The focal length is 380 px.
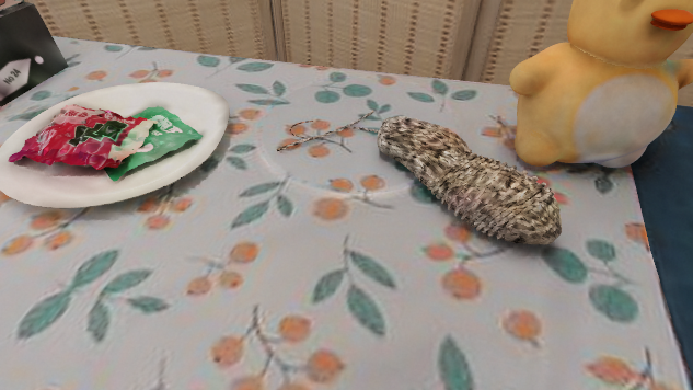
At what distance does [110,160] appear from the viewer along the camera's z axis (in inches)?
13.98

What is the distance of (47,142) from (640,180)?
55.5 cm

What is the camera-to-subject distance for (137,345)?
23.7 cm

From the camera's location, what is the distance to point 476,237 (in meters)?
0.309

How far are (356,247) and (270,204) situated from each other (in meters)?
0.088

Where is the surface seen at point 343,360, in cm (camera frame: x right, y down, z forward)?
(-0.3, 10.5, 23.2)

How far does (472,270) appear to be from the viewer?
285 millimetres

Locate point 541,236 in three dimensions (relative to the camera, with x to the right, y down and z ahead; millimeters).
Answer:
(141, 32, 280)

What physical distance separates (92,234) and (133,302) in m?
0.084

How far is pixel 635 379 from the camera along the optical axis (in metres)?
0.225

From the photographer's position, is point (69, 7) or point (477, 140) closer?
point (477, 140)

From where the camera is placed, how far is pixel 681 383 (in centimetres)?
22.4

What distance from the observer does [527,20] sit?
0.688m

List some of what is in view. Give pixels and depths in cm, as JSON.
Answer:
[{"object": "green snack packet", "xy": [160, 135], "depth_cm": 38.9}, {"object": "red snack packet", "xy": [73, 135], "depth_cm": 37.1}, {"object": "white plate", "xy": [153, 176], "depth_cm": 35.7}, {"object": "yellow plush toy", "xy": [616, 84], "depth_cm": 32.4}]

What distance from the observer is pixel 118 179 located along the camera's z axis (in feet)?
1.163

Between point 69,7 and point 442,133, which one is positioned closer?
point 442,133

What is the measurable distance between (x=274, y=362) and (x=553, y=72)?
32.5cm

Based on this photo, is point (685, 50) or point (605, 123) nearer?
point (605, 123)
